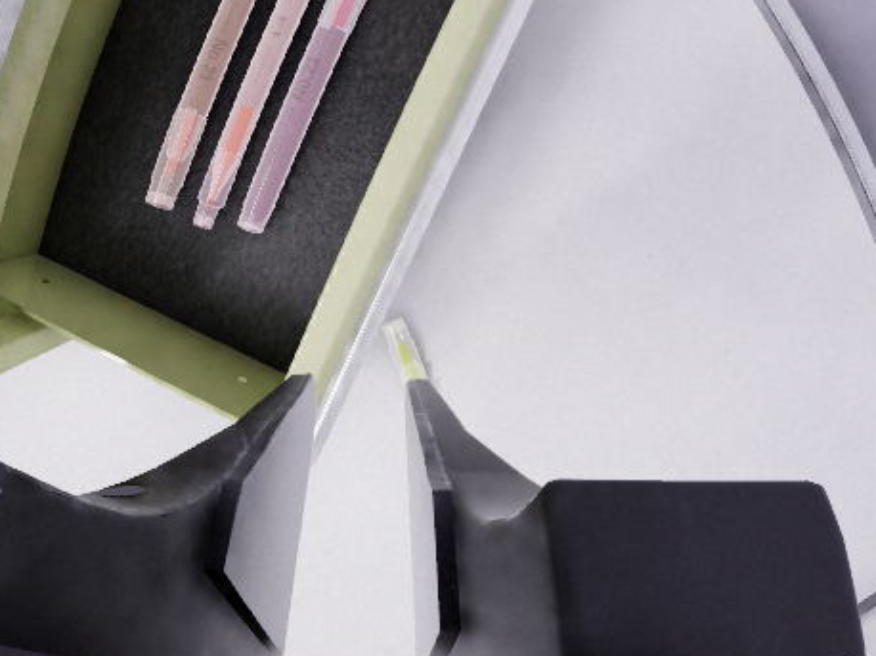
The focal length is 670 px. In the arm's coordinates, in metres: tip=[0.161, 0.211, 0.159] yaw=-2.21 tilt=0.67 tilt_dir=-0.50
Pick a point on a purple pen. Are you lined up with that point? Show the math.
Purple pen: at (278, 146)
Going straight down, the gripper lands at: (413, 275)
Offset right in the image: about -0.046 m
Offset up in the image: about 0.052 m
Image right, in the arm's axes = (cos(yaw), sin(yaw)) = (cos(-2.21), sin(-2.21)) = (-0.597, -0.803)
Image up, in the arm's axes = (-sin(yaw), cos(yaw)) = (0.803, -0.597)
Move = offset right * image right + offset up * image up = -0.046 * (-0.597, -0.803) + 0.052 * (0.803, -0.597) = (0.069, 0.006) m
Goal = tip + move = (0.161, 0.211) + (0.069, 0.006) = (0.230, 0.217) m
Distance to move = sqrt(0.069^2 + 0.006^2) = 0.069 m
Lined up (within 0.02 m)? 0.069 >= 0.02, so no
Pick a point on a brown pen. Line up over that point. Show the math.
Brown pen: at (232, 0)
Going straight down, the gripper lands at: (413, 275)
Offset right in the image: about -0.063 m
Offset up in the image: about 0.109 m
Image right, in the arm's axes = (cos(yaw), sin(yaw)) = (cos(-2.21), sin(-2.21)) = (-0.597, -0.803)
Image up, in the arm's axes = (-sin(yaw), cos(yaw)) = (0.803, -0.597)
Move = offset right * image right + offset up * image up = -0.063 * (-0.597, -0.803) + 0.109 * (0.803, -0.597) = (0.125, -0.014) m
Goal = tip + move = (0.161, 0.211) + (0.125, -0.014) = (0.286, 0.197) m
Distance to move = sqrt(0.125^2 + (-0.014)^2) = 0.126 m
Lined up before the move (within 0.02 m)? 0.126 >= 0.02, so no
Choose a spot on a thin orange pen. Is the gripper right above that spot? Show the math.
Thin orange pen: at (270, 41)
Going straight down, the gripper lands at: (413, 275)
Offset right in the image: about -0.049 m
Offset up in the image: about 0.092 m
Image right, in the arm's axes = (cos(yaw), sin(yaw)) = (cos(-2.21), sin(-2.21)) = (-0.597, -0.803)
Image up, in the arm's axes = (-sin(yaw), cos(yaw)) = (0.803, -0.597)
Move = offset right * image right + offset up * image up = -0.049 * (-0.597, -0.803) + 0.092 * (0.803, -0.597) = (0.103, -0.016) m
Goal = tip + move = (0.161, 0.211) + (0.103, -0.016) = (0.264, 0.195) m
Distance to move = sqrt(0.103^2 + (-0.016)^2) = 0.104 m
Lined up (within 0.02 m)? 0.104 >= 0.02, so no
